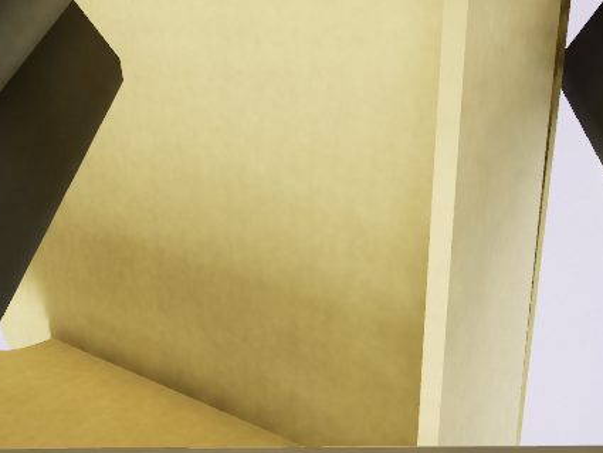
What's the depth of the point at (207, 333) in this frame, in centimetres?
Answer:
Around 14.1 cm.
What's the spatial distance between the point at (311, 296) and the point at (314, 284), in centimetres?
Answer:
Around 0.2 cm.
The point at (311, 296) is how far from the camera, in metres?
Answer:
Around 0.124 m.
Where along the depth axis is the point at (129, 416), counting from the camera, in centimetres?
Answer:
Around 14.3 cm.
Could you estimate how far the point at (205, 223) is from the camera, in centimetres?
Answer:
Around 13.5 cm.
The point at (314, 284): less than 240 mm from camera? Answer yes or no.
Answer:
Yes.
